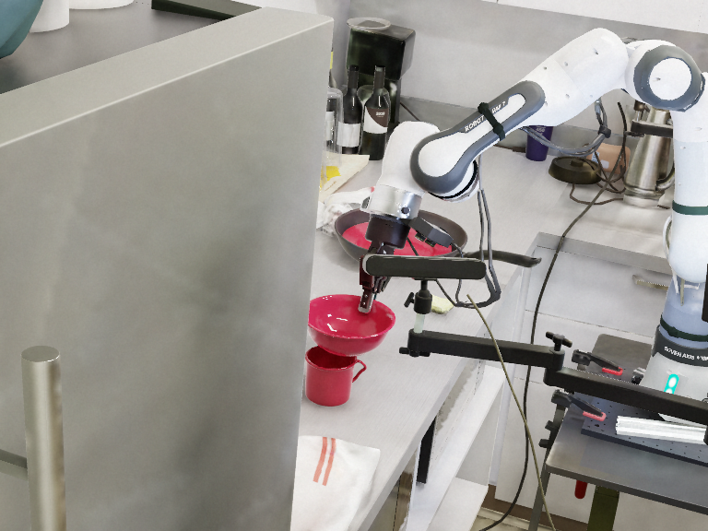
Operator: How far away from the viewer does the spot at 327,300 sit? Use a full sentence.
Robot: From where the picture was taken, the spot at 327,300 is about 1.98 metres away.
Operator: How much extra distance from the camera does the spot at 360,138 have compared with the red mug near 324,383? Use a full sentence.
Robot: The additional distance from the camera to the spot at 360,138, beyond the red mug near 324,383, is 1.38 metres.
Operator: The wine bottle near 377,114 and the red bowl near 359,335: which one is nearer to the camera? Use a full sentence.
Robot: Out of the wine bottle near 377,114 and the red bowl near 359,335, closest to the camera is the red bowl.
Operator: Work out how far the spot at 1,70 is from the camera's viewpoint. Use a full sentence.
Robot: Seen from the camera, the spot at 1,70 lies at a depth of 0.91 metres.
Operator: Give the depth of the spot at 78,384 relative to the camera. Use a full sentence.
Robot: The camera sees the spot at 78,384 at a depth of 0.85 metres.
